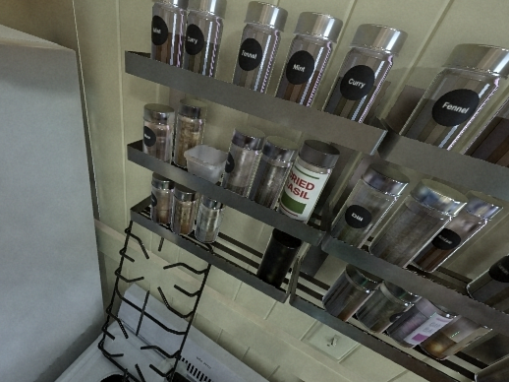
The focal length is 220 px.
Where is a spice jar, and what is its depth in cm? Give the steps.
Position in the image: (264, 29)
Endpoints: (239, 41), (277, 51)
Span in pixels = sqrt((277 - 239)**2 + (51 - 41)**2) = 39 px
Physical span ~ 4.2 cm
Depth = focal length * physical span / span in pixels = 220 * 4.2 / 39 = 23.7 cm
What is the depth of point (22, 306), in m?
0.44
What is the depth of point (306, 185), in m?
0.26
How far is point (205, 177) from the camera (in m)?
0.32
